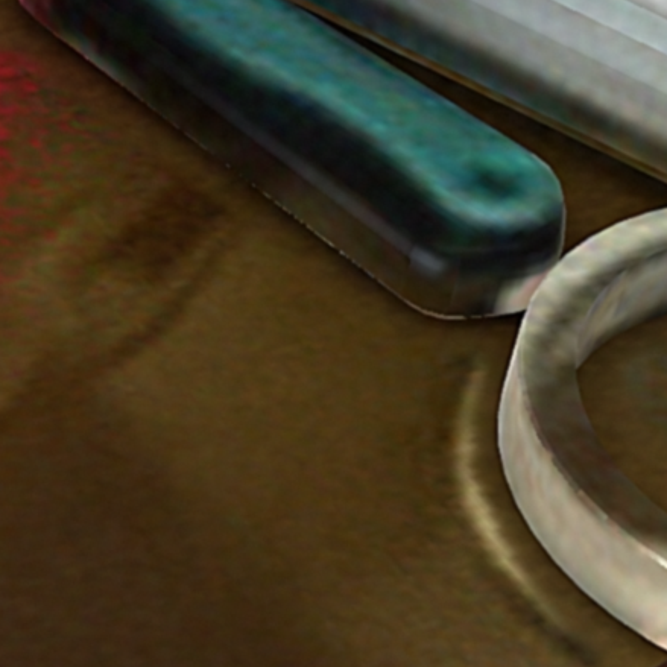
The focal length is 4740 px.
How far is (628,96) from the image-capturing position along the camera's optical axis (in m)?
0.692

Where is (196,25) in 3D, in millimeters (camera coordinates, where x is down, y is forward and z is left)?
(-45, 690, 20)

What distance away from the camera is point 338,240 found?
674mm

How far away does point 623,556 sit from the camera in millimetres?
626

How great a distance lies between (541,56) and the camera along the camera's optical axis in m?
0.696

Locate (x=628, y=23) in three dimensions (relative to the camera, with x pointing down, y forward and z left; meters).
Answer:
(-0.045, 0.690, -0.043)

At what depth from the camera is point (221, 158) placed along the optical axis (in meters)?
0.685

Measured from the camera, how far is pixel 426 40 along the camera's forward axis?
2.312ft

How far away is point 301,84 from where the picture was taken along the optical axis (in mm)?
684

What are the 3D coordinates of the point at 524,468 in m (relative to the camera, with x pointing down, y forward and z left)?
(0.018, 0.641, -0.026)

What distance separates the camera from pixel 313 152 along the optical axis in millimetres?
674

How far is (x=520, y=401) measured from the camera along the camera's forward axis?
64.3 cm
